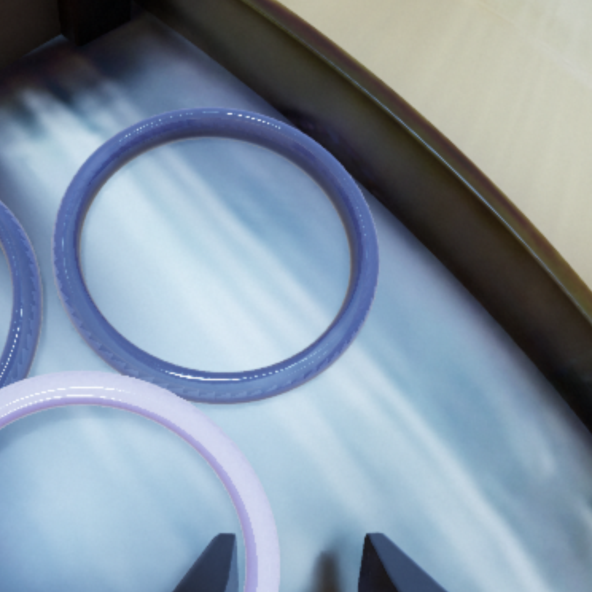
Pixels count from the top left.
Measured from the camera, the lavender bangle bracelet at pixel column 250, row 498 is 9.1 centimeters away.
The dark slate-blue bangle at pixel column 23, row 268 sits 9.9 centimeters from the camera.
By my estimate, the point at column 489, row 522 is 11.2 centimeters from the camera.
From where the picture was taken, the point at column 363, row 358 is about 11.9 centimeters away.
Along the camera's viewing axis, the point at column 514, row 322 is 12.6 centimeters out.
The estimated depth of the point at column 247, row 365 from the camera is 11.2 centimeters.
The point at column 398, row 401 appears at a camera distance of 11.7 centimeters.
From the lens, the point at column 113, row 263 is about 11.3 centimeters away.
